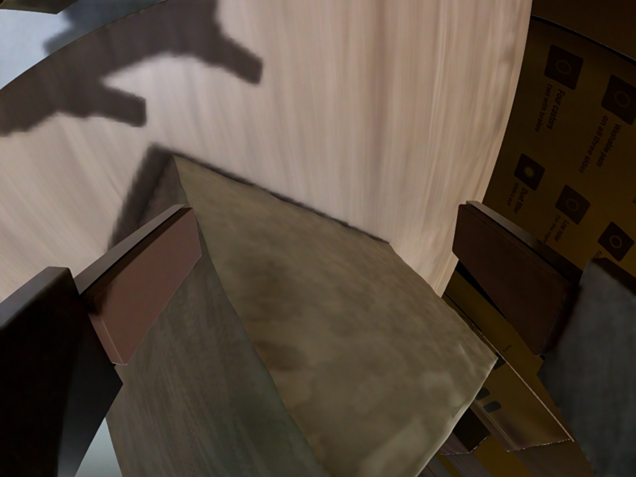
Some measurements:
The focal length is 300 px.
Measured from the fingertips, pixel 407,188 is 26.2 cm away.
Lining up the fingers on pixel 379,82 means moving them 4.4 cm to the right and 5.7 cm up.
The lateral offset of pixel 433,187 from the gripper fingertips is 13.9 cm to the right.
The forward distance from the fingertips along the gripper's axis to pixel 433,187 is 27.0 cm.
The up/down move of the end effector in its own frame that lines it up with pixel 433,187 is 5.1 cm down.
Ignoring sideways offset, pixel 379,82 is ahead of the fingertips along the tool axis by 16.2 cm.
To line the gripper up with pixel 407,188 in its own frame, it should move 9.6 cm to the right and 4.6 cm down.
